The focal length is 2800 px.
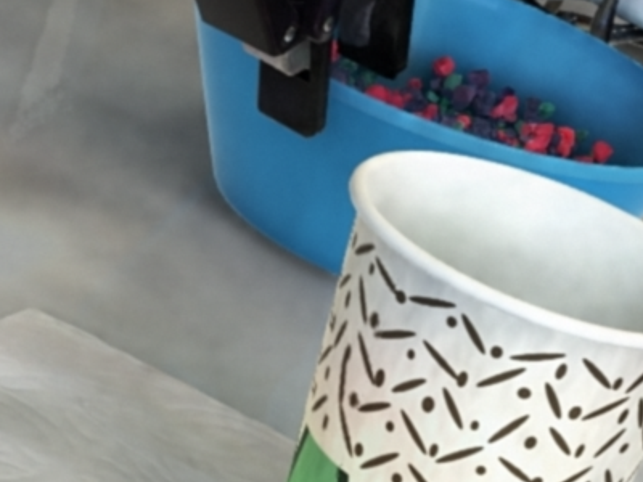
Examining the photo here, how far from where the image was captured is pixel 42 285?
79.3 cm

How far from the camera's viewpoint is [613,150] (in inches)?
37.49

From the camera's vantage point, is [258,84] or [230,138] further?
[230,138]

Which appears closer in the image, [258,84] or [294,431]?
[294,431]

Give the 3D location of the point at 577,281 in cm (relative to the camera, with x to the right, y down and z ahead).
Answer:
(5.9, 1.0, 65.0)

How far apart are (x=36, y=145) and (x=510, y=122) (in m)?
0.179

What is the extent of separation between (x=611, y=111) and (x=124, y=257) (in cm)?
21.0

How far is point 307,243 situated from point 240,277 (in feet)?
0.106

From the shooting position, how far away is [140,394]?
74.3cm

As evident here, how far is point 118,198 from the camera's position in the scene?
0.873 meters

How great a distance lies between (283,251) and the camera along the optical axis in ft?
2.885

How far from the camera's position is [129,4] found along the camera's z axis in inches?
41.73

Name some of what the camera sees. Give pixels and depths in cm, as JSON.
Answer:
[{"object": "patterned paper cup", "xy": [484, 429], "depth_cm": 58.3}]

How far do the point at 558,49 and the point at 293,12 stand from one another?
0.235 meters

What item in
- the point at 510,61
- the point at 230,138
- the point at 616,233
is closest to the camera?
the point at 616,233

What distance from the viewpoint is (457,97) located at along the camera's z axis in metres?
0.970

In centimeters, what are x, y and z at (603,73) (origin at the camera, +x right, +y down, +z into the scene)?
(9.8, -5.8, 96.9)

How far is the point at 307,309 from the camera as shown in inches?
33.17
